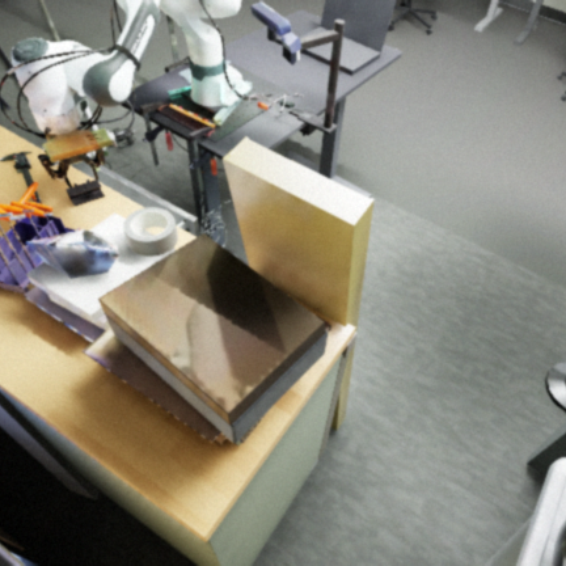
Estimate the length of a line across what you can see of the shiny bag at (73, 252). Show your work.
Physical span ~ 9.3 cm
Edges: (69, 232), (78, 277)
Span in the image = sqrt((78 - 69)**2 + (277 - 232)**2) = 46 px
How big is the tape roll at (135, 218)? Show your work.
Physical span ~ 10.3 cm
Edges: (127, 239), (175, 223)
Span in the image = sqrt((175 - 127)**2 + (239 - 223)**2) = 51 px
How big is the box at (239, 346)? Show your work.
Physical span ~ 34.4 cm
Edges: (150, 266), (288, 391)
Span in the image = sqrt((288 - 150)**2 + (391 - 266)**2) = 186 px
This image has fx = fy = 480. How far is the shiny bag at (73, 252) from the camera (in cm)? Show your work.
Distance from the camera = focal length * physical span / span in the image = 480 * 9.3 / 46 = 97.0 cm
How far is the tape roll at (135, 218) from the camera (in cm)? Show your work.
Distance from the camera = focal length * physical span / span in the image = 480 * 10.3 / 51 = 96.9 cm
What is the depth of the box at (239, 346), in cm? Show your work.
Distance from the camera = focal length * physical span / span in the image = 480 * 34.4 / 186 = 88.8 cm
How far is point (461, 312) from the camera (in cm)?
237.0
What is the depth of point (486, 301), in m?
2.44
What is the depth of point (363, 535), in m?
1.68
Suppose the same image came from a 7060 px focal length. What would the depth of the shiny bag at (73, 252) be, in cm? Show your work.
Distance from the camera = focal length * physical span / span in the image = 7060 * 9.3 / 46 = 1427.3 cm
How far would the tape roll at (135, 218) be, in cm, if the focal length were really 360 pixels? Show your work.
Distance from the camera = focal length * physical span / span in the image = 360 * 10.3 / 51 = 72.7 cm
